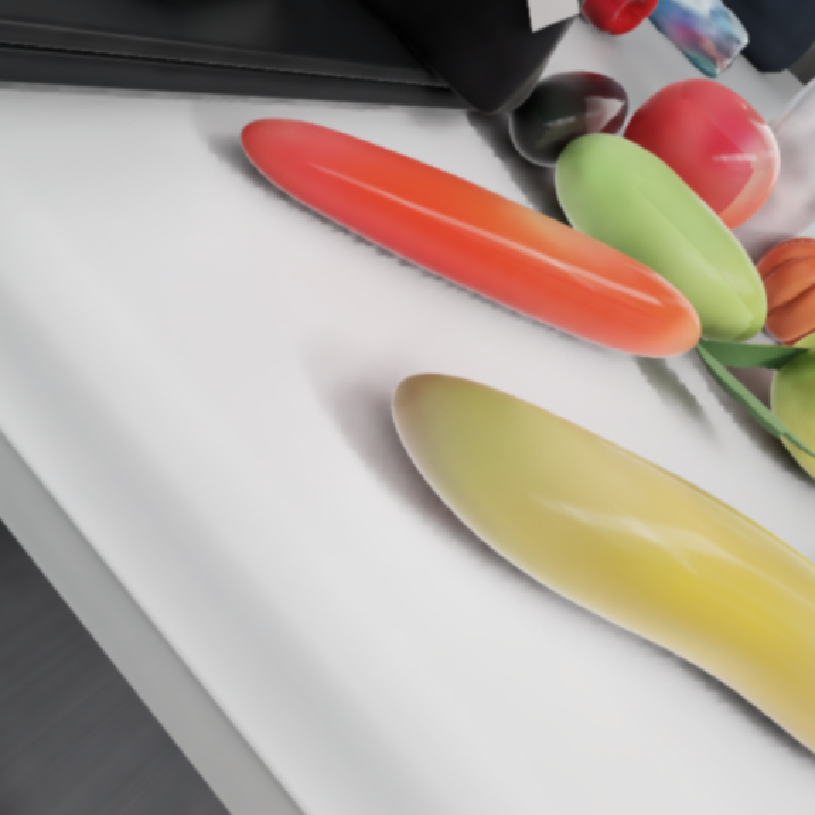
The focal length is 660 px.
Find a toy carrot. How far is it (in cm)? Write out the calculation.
Pixel: (566, 263)
Opposite edges: (521, 313), (564, 225)
Span in pixels = √((564 − 521)² + (313 − 225)²) = 98 px
Actual span ≈ 3.0 cm
Depth = focal length × actual span ÷ span in pixels = 660 × 3.0 ÷ 98 = 20.2 cm
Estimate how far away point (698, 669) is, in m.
0.168
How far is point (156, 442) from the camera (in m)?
0.123
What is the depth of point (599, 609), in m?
0.141
